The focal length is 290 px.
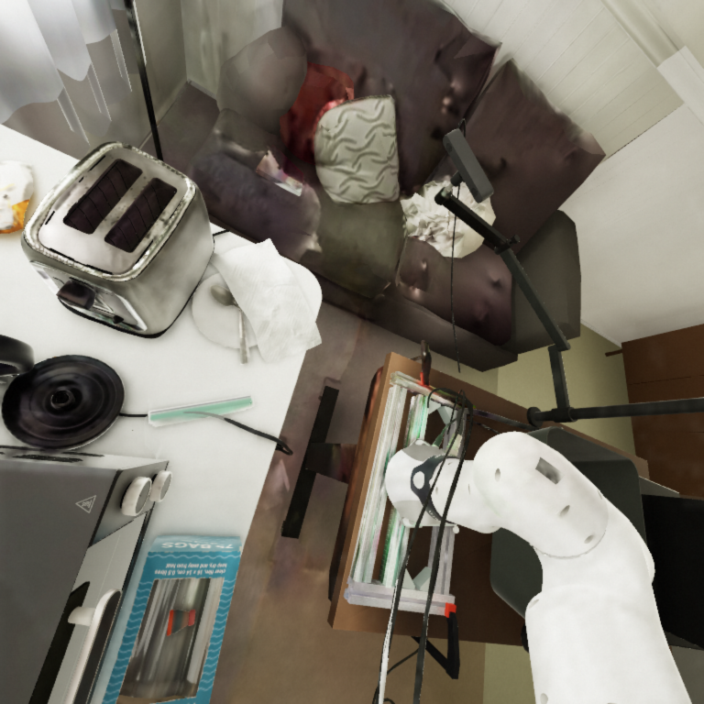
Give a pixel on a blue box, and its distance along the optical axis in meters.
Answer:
(164,665), 0.402 meters

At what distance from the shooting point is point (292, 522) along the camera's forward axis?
3.751ft

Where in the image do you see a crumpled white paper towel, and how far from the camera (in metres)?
(292, 323), 0.646 metres

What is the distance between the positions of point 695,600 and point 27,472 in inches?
54.35

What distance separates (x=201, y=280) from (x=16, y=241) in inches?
11.18

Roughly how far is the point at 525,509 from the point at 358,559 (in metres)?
0.415

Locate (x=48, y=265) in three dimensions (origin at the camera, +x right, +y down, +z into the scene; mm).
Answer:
(-384, -109, 364)

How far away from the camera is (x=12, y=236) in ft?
1.613

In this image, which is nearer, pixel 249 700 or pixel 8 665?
pixel 8 665

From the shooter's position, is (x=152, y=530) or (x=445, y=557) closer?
(x=152, y=530)

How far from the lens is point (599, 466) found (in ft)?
2.941

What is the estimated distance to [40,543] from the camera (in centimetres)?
27.7

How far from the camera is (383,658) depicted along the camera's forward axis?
0.253m

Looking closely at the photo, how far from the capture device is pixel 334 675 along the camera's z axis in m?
1.148

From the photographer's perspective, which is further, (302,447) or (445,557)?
(302,447)

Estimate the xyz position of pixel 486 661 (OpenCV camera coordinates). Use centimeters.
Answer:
(66.3, 152.8, 142.3)

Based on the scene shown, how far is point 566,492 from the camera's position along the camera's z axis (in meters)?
0.315

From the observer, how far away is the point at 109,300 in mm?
420

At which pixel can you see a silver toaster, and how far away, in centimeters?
(147, 269), 40.2 centimeters

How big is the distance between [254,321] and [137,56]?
2.908 ft
